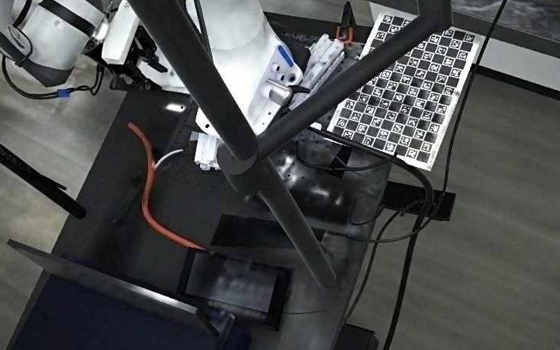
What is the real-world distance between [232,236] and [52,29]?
0.453m

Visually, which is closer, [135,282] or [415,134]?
[135,282]

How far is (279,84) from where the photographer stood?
3.929 ft

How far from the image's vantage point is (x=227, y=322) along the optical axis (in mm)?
1031

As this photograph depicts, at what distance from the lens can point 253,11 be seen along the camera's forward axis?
111.2 cm

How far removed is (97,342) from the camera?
1.079 m

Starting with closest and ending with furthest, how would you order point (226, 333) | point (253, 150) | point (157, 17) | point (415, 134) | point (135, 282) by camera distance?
point (157, 17) → point (253, 150) → point (226, 333) → point (135, 282) → point (415, 134)

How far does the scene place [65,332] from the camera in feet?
3.619

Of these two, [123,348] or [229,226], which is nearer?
[123,348]

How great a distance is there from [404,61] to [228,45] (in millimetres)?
352

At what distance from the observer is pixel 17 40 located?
1032 millimetres

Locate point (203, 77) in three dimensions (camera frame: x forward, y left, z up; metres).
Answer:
(0.588, 0.064, 0.082)

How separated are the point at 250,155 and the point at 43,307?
59.9 cm

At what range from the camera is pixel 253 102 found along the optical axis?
1198 mm

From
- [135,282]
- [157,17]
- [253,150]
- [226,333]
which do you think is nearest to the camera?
[157,17]

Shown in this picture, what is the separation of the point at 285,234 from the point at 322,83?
30.6 cm

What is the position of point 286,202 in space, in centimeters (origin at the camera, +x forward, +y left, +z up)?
(83.9, -0.8, -3.4)

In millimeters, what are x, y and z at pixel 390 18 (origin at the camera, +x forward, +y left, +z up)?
(1343, -213, 302)

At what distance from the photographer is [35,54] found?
3.555ft

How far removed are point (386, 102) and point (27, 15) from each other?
0.641 m

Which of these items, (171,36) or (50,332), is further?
(50,332)

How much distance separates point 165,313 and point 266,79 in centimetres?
43.9

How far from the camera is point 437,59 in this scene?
4.211 ft
